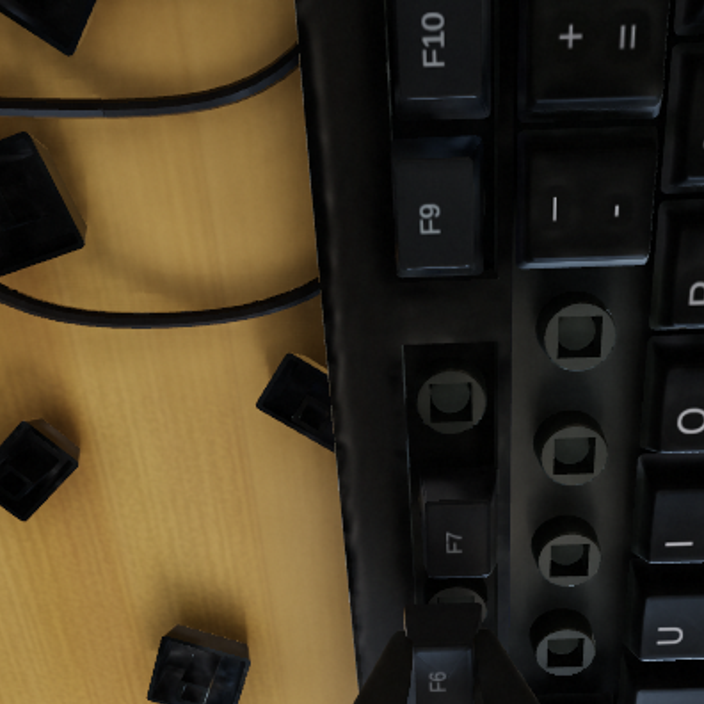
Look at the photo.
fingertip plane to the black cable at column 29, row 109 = 0.021 metres
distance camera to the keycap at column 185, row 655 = 0.138 metres
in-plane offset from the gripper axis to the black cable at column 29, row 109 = left 0.060 metres, then up 0.081 metres
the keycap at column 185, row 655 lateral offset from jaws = left 0.053 metres
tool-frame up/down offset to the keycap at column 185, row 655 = down 0.025 metres
